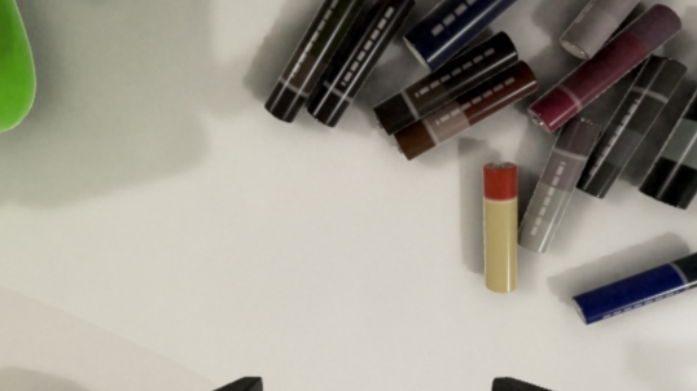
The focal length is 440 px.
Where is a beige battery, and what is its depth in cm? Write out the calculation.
Position in the image: (496, 259)
Opposite edges: (499, 160), (499, 292)
Size in pixels = 292 − 160 = 132 px
Physical size ≈ 4.5 cm
Depth = focal length × physical size / size in pixels = 440 × 4.5 / 132 = 15.0 cm
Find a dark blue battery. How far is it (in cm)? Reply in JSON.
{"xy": [587, 304], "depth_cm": 14.8}
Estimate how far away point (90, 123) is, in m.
0.145
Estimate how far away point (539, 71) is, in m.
0.134
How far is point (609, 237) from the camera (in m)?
0.150
